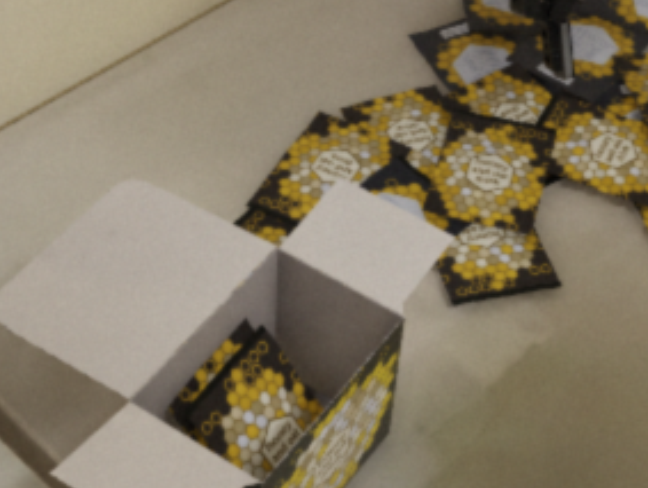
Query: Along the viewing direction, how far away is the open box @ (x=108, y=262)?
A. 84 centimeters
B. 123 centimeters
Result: A.
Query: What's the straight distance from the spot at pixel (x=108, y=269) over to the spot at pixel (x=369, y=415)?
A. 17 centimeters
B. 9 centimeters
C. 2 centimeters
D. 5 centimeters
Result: A.
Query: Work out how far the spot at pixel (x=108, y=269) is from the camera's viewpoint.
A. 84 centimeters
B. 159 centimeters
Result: A.
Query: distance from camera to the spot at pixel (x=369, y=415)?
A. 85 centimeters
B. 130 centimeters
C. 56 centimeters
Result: A.
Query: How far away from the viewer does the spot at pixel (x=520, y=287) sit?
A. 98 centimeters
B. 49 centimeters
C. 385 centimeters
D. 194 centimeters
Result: A.
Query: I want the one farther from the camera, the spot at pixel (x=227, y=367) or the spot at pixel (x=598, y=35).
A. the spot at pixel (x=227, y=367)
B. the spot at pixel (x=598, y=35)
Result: B.
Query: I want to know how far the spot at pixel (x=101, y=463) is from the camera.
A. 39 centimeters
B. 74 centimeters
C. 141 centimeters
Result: B.
